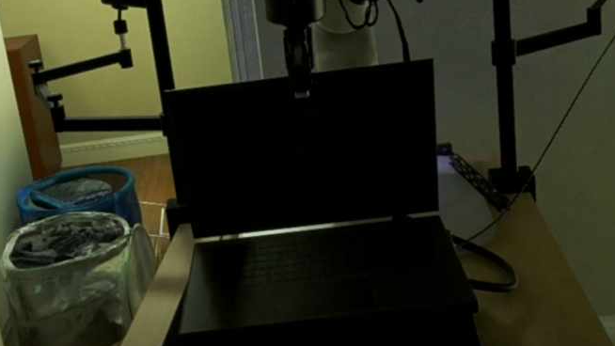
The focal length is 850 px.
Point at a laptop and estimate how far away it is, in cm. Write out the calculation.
Pixel: (370, 113)
Edge pixels: (178, 165), (436, 134)
Apparent size = sqrt((436 - 178)**2 + (165 - 134)**2) = 260 px
Real size ~ 33.8 cm
Distance = focal length * real size / apparent size = 850 * 33.8 / 260 = 110.5 cm
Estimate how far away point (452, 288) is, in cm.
97.9
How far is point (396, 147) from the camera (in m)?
1.110
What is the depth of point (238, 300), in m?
1.014
